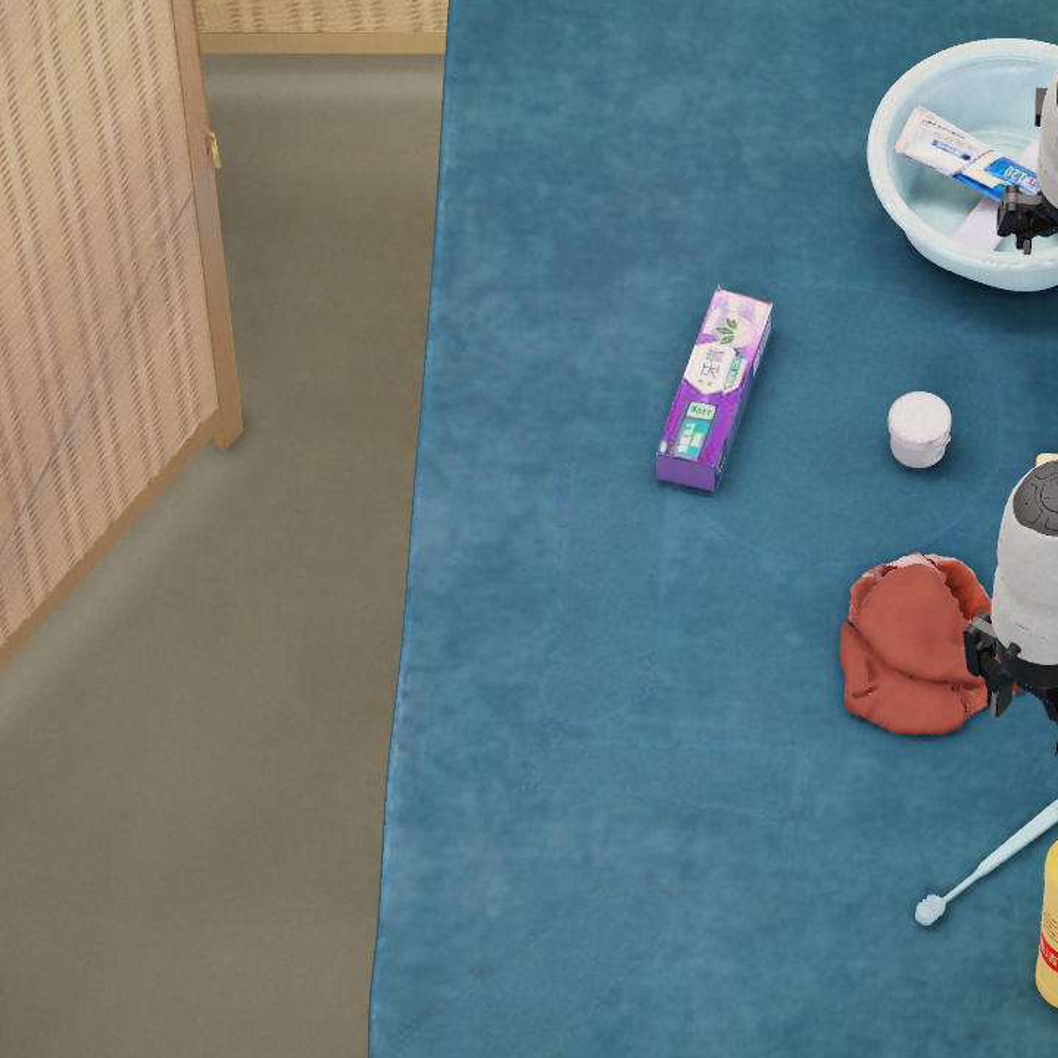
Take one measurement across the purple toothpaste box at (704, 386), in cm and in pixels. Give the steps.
Real size ≈ 5.9 cm
Edges: (682, 379), (745, 401)
Size in pixels = √((745 - 682)² + (401 - 379)²) = 67 px
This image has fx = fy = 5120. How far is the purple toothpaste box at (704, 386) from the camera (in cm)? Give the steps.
Distance = focal length · real size / size in pixels = 5120 · 5.9 / 67 = 450.9 cm
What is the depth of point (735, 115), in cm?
475.3
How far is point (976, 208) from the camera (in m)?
4.676
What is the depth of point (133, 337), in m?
5.156
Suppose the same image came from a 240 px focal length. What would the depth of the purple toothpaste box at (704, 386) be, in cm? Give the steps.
Distance = focal length · real size / size in pixels = 240 · 5.9 / 67 = 21.1 cm
